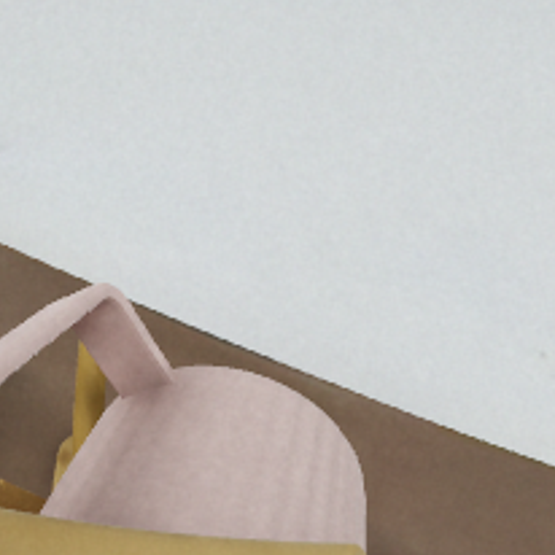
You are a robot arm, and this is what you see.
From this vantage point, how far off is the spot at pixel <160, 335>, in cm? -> The camera is 33.7 centimeters from the spot at pixel <160, 335>.
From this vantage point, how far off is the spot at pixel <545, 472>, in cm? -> The camera is 25.2 centimeters from the spot at pixel <545, 472>.
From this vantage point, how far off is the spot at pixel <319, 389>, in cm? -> The camera is 30.1 centimeters from the spot at pixel <319, 389>.
